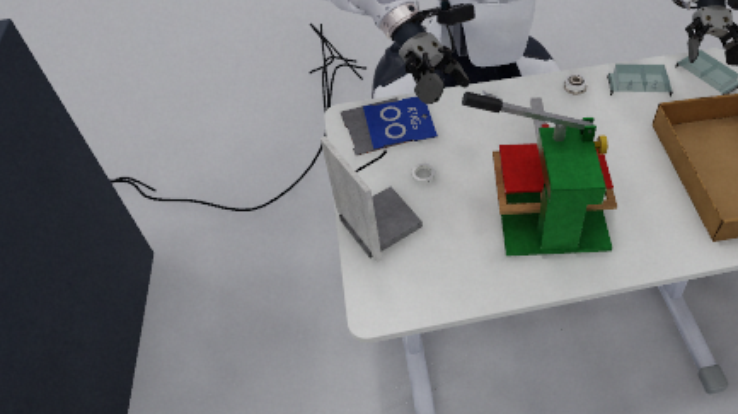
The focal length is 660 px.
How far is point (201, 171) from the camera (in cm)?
230.8
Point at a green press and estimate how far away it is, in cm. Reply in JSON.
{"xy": [549, 176], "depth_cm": 112.7}
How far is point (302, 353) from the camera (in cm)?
183.4
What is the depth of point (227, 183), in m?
2.267
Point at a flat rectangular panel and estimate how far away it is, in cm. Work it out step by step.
Pixel: (399, 115)
Edges: (368, 128), (431, 115)
Span in pixels = √((431 − 368)² + (128 − 115)²) = 64 px
Physical span ≈ 14.2 cm
Depth = focal length × physical span / span in pixels = 660 × 14.2 / 64 = 146.4 cm
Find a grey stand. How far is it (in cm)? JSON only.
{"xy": [372, 232], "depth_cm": 115.1}
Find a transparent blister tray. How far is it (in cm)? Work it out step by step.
Pixel: (638, 82)
Edges: (608, 78), (669, 80)
Span in pixels = √((669 − 608)² + (80 − 78)²) = 61 px
Physical span ≈ 13.6 cm
Depth = focal length × physical span / span in pixels = 660 × 13.6 / 61 = 147.1 cm
